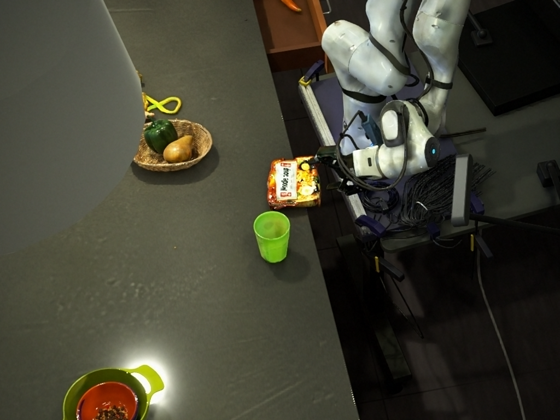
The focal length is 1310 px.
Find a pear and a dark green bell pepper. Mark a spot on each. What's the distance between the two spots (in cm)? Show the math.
Pear: pixel (174, 149), depth: about 335.7 cm
Dark green bell pepper: pixel (168, 134), depth: about 338.6 cm
Difference across the image: about 4.4 cm
Depth difference = 338.6 - 335.7 = 2.9 cm
Straight-line distance = sqrt(difference across the image^2 + depth difference^2) = sqrt(4.4^2 + 2.9^2) = 5.3 cm
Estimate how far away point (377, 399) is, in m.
4.008
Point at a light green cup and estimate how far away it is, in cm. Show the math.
Pixel: (264, 226)
Opposite edges: (271, 211), (271, 262)
Span in pixels = 262 - 211 = 51 px
True span: about 12.8 cm
Depth = focal length * true span / span in pixels = 1310 * 12.8 / 51 = 328.8 cm
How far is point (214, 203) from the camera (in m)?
3.342
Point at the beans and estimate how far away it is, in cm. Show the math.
Pixel: (105, 412)
Opposite edges: (98, 412), (126, 412)
Span in pixels = 126 - 98 = 28 px
True span: about 6.5 cm
Depth = focal length * true span / span in pixels = 1310 * 6.5 / 28 = 304.1 cm
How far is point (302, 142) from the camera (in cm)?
468.8
